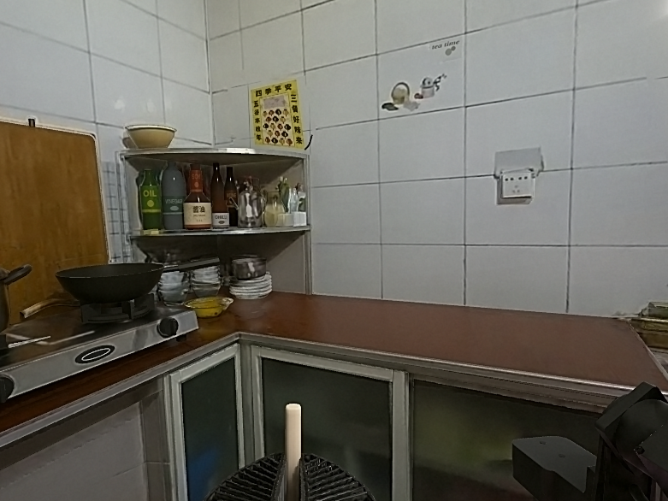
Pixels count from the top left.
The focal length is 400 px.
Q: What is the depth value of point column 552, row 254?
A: 144.1 centimetres
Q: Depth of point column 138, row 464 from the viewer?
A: 110.5 centimetres
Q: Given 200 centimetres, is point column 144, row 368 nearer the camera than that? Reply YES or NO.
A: YES
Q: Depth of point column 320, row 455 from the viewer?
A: 124.5 centimetres
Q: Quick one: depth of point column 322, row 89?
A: 175.4 centimetres
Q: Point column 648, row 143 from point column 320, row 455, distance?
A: 139.0 centimetres
